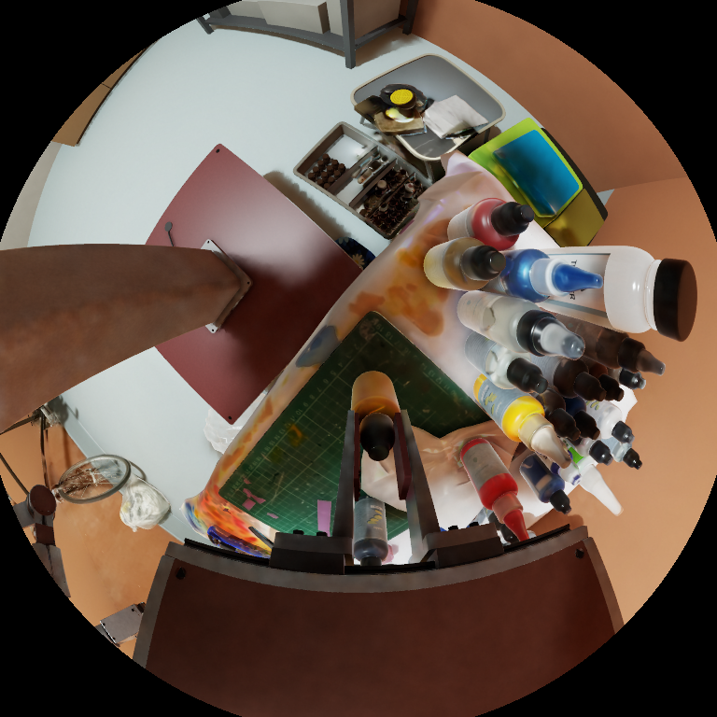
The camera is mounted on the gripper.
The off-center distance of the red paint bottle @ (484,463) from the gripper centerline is 4.0 inches right.
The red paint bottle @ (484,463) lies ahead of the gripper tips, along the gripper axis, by 0.8 inches.
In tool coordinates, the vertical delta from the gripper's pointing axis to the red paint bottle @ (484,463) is 3.0 inches down.
